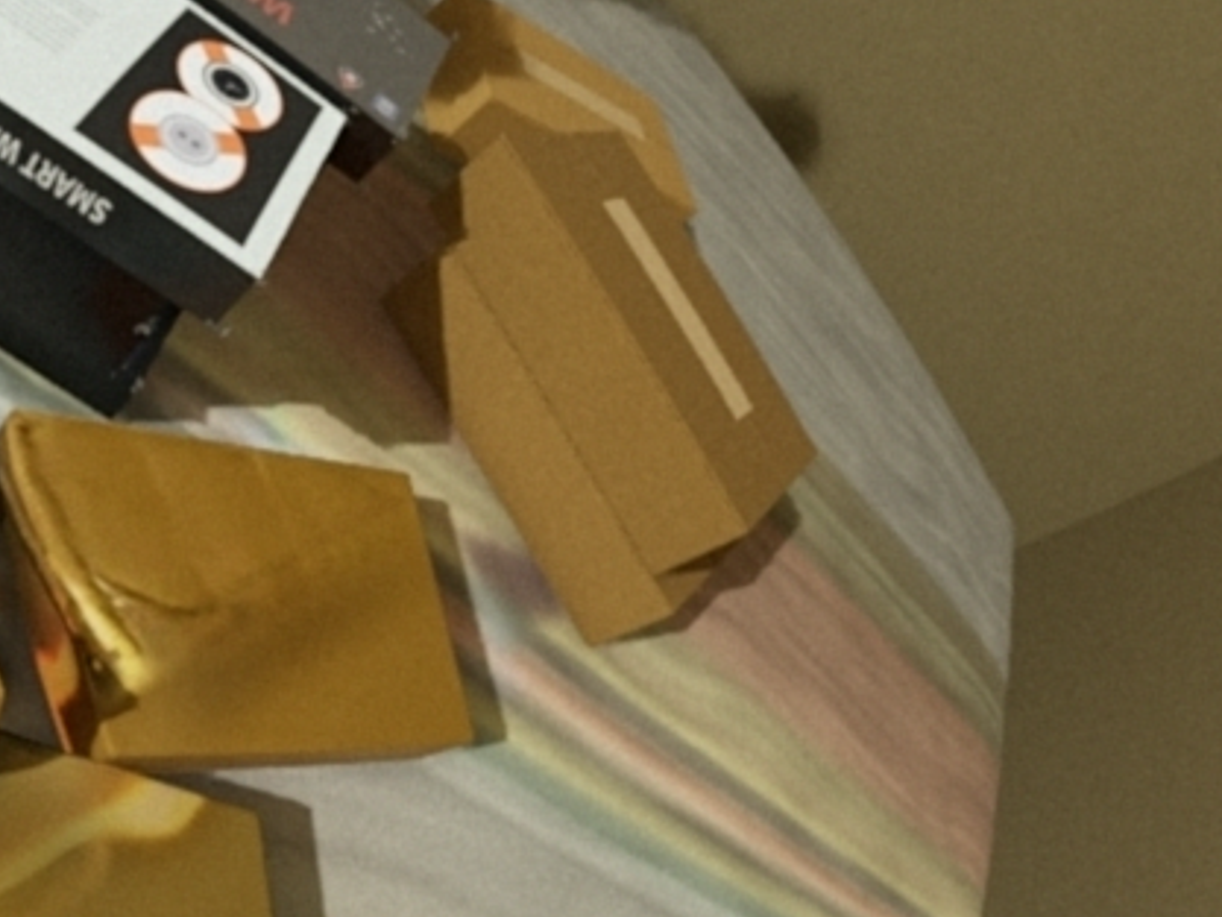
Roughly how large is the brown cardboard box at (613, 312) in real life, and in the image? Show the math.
Physical size ≈ 20.2 cm
Endpoints: (505, 135), (748, 532)
Size in pixels = √((748 - 505)² + (532 - 135)²) = 465 px
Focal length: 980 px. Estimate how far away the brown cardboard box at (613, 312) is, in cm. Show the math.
Distance = focal length · physical size / size in pixels = 980 · 20.2 / 465 = 42.6 cm
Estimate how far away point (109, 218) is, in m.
0.255
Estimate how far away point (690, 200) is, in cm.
65.8
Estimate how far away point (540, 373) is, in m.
0.436
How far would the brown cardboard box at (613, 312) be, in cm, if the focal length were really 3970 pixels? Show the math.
Distance = focal length · physical size / size in pixels = 3970 · 20.2 / 465 = 172.5 cm
